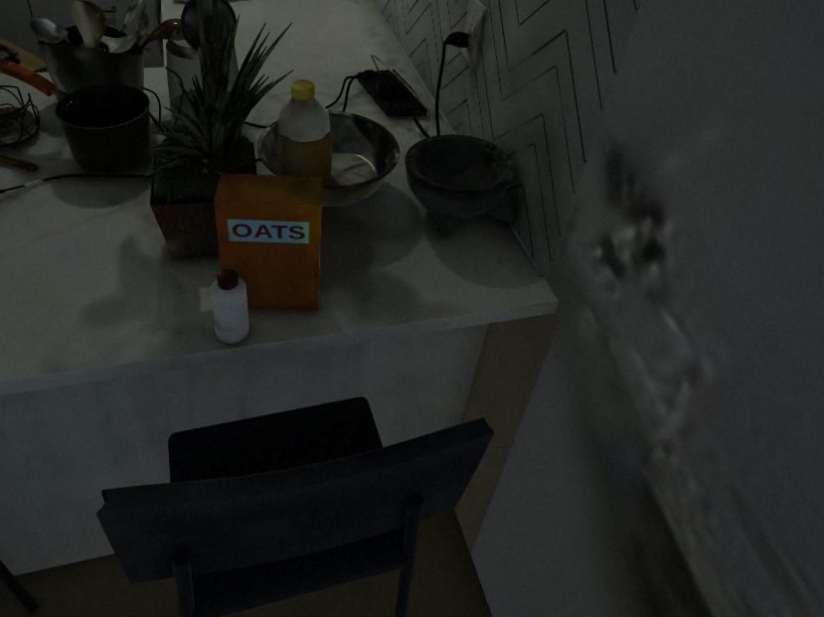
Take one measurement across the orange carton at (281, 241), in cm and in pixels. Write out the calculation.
Actual size ≈ 14.7 cm
Edge pixels: (217, 240), (319, 243)
Size in the image = √((319 − 217)² + (243 − 240)²) = 102 px
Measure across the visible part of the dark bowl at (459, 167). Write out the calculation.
Actual size ≈ 19.0 cm
Edge pixels: (411, 190), (514, 173)
Size in the image = √((514 − 411)² + (190 − 173)²) = 104 px
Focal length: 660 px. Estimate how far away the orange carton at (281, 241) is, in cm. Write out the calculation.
Depth = focal length × actual size ÷ size in the image = 660 × 14.7 ÷ 102 = 95.1 cm
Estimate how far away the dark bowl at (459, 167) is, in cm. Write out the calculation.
Depth = focal length × actual size ÷ size in the image = 660 × 19.0 ÷ 104 = 120.6 cm
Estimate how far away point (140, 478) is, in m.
1.45
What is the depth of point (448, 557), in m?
1.68
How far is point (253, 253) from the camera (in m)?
0.97
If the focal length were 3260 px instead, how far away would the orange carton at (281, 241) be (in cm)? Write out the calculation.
Depth = focal length × actual size ÷ size in the image = 3260 × 14.7 ÷ 102 = 469.8 cm
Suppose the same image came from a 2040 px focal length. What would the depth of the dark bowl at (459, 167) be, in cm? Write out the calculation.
Depth = focal length × actual size ÷ size in the image = 2040 × 19.0 ÷ 104 = 372.7 cm
